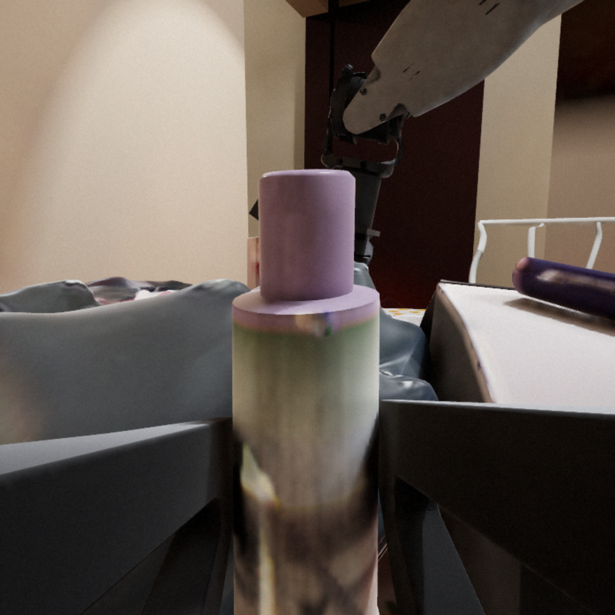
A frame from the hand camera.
the small bottle located at (319, 473) or pixel (61, 259) farther away ... pixel (61, 259)
pixel (121, 144) or pixel (35, 351) farther away ... pixel (121, 144)
pixel (162, 181) or pixel (28, 395) farther away ... pixel (162, 181)
pixel (152, 154) or pixel (456, 365) farther away ... pixel (152, 154)
Euclidean distance pixel (121, 144) to the small bottle located at (319, 473) ... 1.344m
